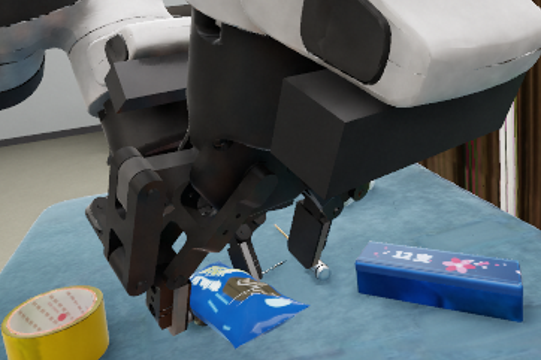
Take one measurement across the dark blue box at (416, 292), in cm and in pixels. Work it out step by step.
Actual span ≈ 16.0 cm
Opposite edges: (357, 283), (522, 309)
Span in pixels = √((522 - 357)² + (309 - 283)²) = 167 px
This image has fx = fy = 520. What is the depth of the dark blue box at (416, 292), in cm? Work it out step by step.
Distance = focal length · actual span / span in pixels = 520 · 16.0 / 167 = 49.8 cm
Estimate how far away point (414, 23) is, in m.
0.125
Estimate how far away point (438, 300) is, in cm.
51.6
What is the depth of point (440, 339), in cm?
47.1
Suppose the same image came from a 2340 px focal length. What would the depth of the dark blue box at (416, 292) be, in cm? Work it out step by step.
Distance = focal length · actual span / span in pixels = 2340 · 16.0 / 167 = 224.2 cm
